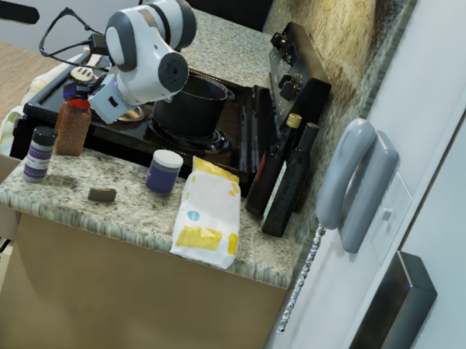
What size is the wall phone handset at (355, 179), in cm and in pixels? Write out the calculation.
Actual size ≈ 18.3 cm
Opposite edges: (334, 229), (378, 129)
Size in the image = √((378 - 334)² + (229 - 129)²) = 109 px
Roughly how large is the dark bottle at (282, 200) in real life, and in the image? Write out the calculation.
Actual size ≈ 21.4 cm
Opposite edges: (269, 235), (303, 149)
Size in the image = √((303 - 269)² + (235 - 149)²) = 92 px
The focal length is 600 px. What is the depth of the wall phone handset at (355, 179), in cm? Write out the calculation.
Depth = focal length · actual size / size in the image = 600 · 18.3 / 109 = 100.7 cm
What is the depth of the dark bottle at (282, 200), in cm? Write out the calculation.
Depth = focal length · actual size / size in the image = 600 · 21.4 / 92 = 139.6 cm
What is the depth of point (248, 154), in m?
1.570
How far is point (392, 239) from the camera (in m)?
0.836
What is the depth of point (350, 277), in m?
0.961
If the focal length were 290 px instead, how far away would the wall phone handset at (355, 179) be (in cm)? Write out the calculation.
Depth = focal length · actual size / size in the image = 290 · 18.3 / 109 = 48.7 cm
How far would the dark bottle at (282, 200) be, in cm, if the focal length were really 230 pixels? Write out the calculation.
Depth = focal length · actual size / size in the image = 230 · 21.4 / 92 = 53.5 cm
